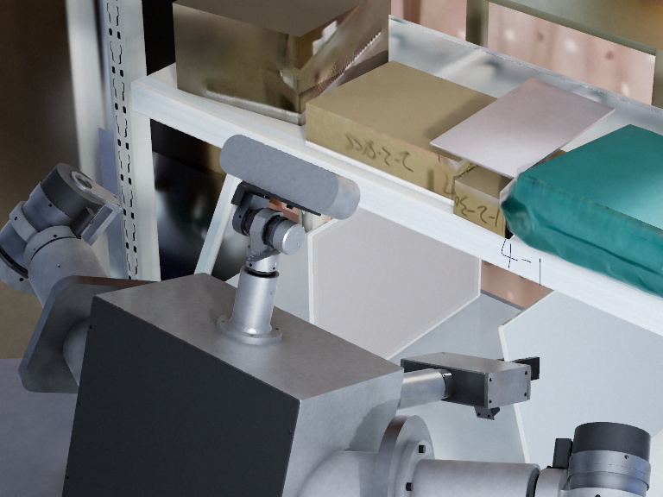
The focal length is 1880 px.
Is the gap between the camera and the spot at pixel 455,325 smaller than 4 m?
yes
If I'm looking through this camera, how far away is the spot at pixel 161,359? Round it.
~1.9 m
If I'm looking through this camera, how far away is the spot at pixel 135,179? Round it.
~2.8 m
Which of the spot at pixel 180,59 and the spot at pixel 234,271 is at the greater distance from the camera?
the spot at pixel 234,271
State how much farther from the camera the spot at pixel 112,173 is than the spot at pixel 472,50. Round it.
~1.1 m
